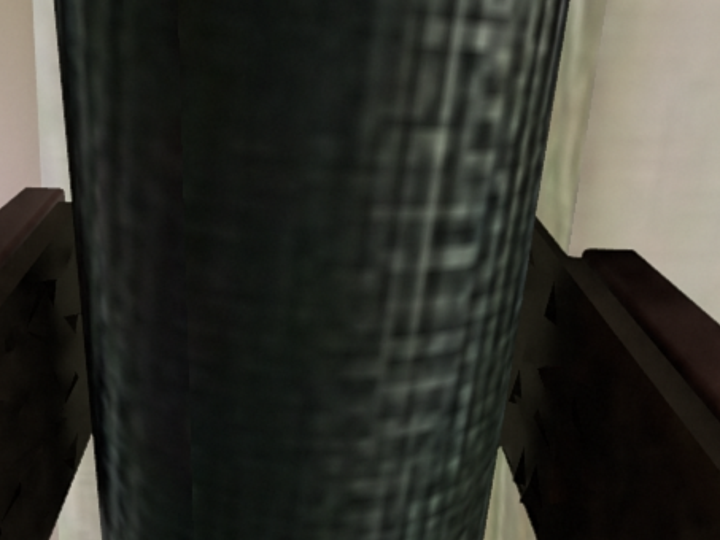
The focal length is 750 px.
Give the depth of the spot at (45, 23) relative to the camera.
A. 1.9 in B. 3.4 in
B. 3.4 in
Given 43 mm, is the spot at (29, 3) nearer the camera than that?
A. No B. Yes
A. No
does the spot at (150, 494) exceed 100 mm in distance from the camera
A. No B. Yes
A. No
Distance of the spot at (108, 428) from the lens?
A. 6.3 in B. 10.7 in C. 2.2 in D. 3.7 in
C. 2.2 in
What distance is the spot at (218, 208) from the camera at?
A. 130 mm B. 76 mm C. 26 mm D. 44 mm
D. 44 mm
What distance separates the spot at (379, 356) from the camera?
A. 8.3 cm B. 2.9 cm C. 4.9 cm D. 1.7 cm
C. 4.9 cm
